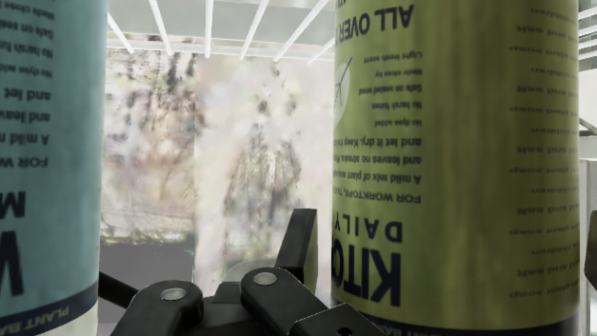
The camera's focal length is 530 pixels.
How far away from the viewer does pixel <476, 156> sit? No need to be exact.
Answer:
12 cm
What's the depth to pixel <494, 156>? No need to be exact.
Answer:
12 cm
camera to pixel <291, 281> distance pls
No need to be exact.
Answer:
11 cm
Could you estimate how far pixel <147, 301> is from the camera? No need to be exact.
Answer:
11 cm
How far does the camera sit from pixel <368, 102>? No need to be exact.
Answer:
13 cm
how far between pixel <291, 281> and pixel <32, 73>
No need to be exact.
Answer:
7 cm
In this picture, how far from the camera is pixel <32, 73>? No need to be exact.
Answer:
11 cm
